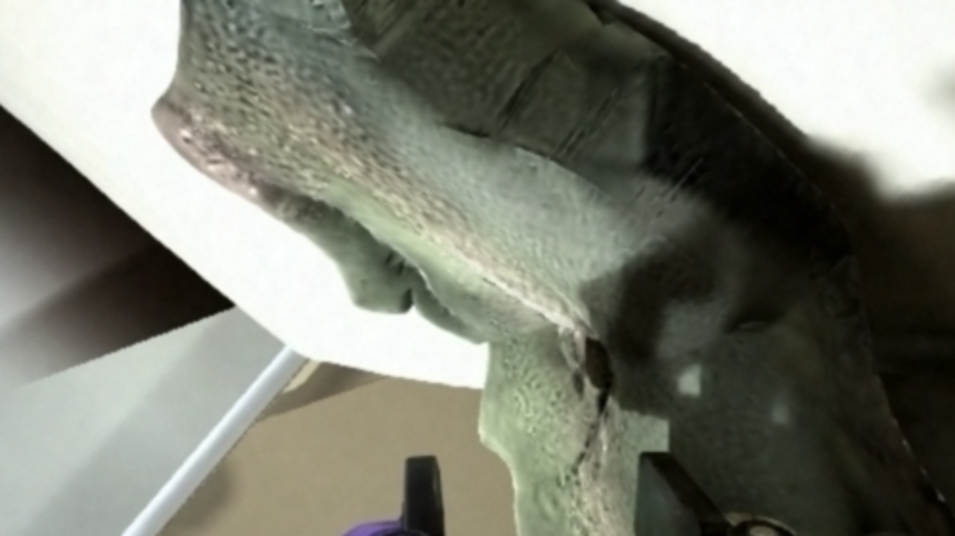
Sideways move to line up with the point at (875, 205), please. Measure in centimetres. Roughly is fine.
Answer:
Best guess: 8 cm right.
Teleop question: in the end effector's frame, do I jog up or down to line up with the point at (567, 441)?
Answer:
It's down in the gripper's frame.
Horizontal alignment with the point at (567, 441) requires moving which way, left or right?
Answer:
Right, as far as I can tell.
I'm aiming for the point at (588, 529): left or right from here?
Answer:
It's right for the point at (588, 529).
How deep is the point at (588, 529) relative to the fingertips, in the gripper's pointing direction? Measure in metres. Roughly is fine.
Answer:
0.03 m more.
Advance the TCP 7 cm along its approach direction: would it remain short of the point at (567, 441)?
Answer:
no
